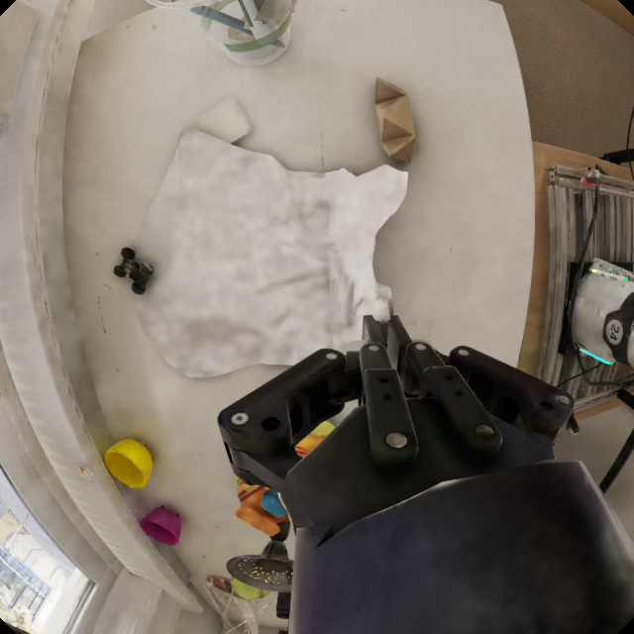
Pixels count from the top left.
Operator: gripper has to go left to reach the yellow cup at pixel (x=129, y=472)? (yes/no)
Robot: Yes.
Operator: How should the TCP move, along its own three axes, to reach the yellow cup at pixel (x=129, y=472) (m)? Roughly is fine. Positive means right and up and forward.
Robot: (-0.26, -0.20, 0.02)
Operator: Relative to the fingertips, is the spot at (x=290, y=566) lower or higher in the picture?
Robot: Lower.
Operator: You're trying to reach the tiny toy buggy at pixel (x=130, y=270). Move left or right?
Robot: left
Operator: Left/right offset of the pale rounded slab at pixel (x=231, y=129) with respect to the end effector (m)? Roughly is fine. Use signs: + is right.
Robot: -0.10
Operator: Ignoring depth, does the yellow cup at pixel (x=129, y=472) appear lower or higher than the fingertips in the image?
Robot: Lower.
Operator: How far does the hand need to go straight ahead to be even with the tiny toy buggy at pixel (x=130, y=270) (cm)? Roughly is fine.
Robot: 6
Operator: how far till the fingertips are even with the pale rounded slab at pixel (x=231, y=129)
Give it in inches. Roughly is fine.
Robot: 3
